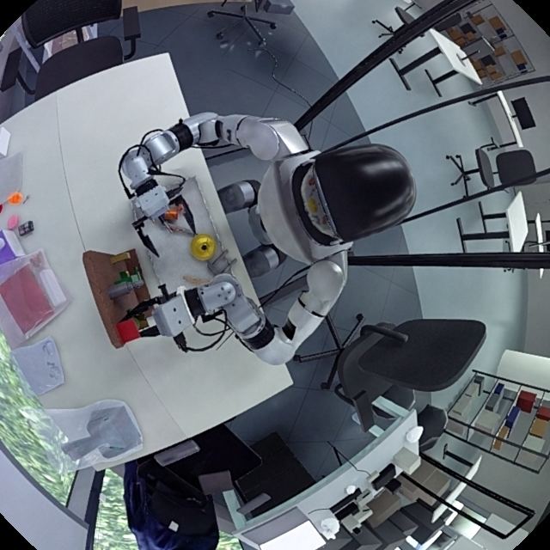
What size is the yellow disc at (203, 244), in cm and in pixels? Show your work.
Actual span ≈ 6.7 cm
Edge pixels: (197, 258), (208, 235)
Span in the image = √((208 − 197)² + (258 − 235)²) = 25 px
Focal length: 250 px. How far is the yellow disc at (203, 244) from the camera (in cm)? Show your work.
Depth = focal length × actual span ÷ span in the image = 250 × 6.7 ÷ 25 = 67.0 cm
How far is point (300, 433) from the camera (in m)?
1.70
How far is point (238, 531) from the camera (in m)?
0.78
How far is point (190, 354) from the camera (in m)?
0.66
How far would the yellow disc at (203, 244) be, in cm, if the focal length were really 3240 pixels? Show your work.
Depth = focal length × actual span ÷ span in the image = 3240 × 6.7 ÷ 25 = 868.3 cm
